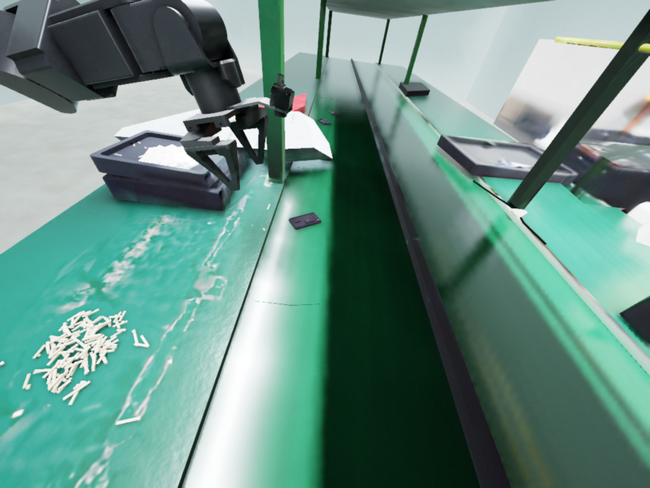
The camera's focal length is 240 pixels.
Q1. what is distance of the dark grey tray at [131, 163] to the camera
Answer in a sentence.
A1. The depth at the dark grey tray at [131, 163] is 479 millimeters.

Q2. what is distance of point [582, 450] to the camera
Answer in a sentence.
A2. The depth at point [582, 450] is 288 millimeters.

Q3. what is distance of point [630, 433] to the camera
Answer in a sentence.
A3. The depth at point [630, 433] is 306 millimeters.

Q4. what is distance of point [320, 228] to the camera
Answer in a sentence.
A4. The depth at point [320, 228] is 544 millimeters.

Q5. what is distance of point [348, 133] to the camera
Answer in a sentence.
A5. The depth at point [348, 133] is 1043 millimeters.

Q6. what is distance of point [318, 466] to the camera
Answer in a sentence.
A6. The depth at point [318, 466] is 253 millimeters.

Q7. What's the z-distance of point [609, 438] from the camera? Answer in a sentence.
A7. From the viewpoint of this photo, point [609, 438] is 300 millimeters away.

